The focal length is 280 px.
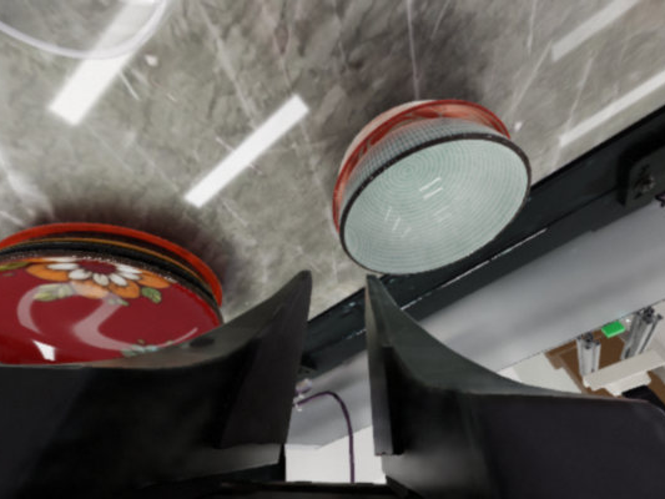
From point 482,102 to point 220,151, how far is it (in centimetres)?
18.6

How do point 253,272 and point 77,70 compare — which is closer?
point 77,70

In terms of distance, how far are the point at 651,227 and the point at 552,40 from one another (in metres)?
0.332

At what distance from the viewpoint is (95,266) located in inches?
7.54

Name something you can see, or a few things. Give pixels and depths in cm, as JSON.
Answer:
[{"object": "plate", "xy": [101, 241], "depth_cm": 18.4}, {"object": "light green bowl", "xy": [454, 175], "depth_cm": 18.6}]

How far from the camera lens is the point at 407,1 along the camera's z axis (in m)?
0.148

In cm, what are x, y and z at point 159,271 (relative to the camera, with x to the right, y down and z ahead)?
(-11.1, 1.4, 18.9)

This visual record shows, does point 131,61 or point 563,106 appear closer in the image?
point 131,61

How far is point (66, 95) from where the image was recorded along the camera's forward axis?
0.521 ft

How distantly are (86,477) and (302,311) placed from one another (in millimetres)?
95

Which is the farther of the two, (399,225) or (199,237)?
(199,237)

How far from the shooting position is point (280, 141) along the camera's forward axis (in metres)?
0.191

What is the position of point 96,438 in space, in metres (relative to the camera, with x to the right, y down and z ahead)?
(-0.025, 0.021, 0.032)

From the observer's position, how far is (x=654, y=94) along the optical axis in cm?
20.6

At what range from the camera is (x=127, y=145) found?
18.0 centimetres

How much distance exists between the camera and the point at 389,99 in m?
0.182

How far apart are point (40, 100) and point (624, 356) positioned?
1.221m

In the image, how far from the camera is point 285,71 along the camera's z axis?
164mm
